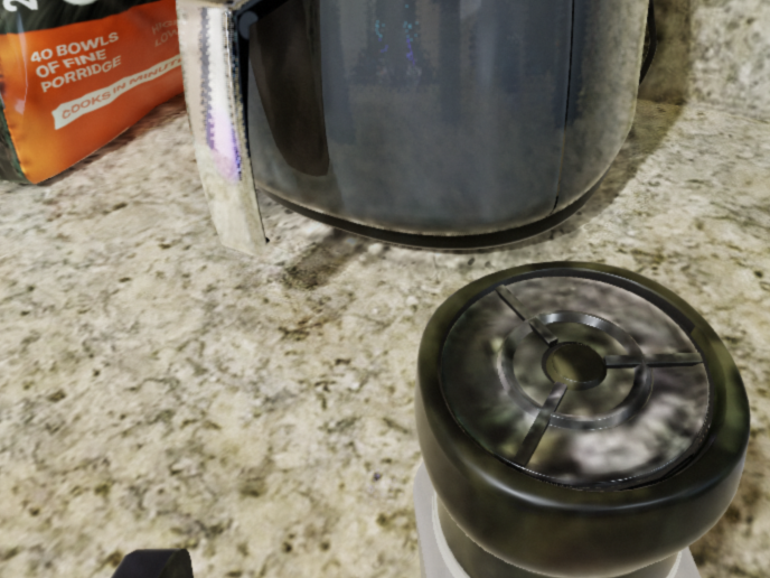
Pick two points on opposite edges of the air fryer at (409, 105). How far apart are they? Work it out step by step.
Actual span ~ 17.7 cm
Edges: (183, 86), (564, 118)
Span in pixels = sqrt((564 - 183)**2 + (118 - 86)**2) = 382 px
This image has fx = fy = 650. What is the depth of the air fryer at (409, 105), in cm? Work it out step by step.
Depth = focal length * actual span / span in pixels = 650 * 17.7 / 382 = 30.1 cm
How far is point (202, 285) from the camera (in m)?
0.369
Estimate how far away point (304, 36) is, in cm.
29.8
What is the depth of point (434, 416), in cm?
9.4
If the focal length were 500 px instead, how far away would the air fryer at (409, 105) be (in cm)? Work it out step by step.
Depth = focal length * actual span / span in pixels = 500 * 17.7 / 382 = 23.2 cm
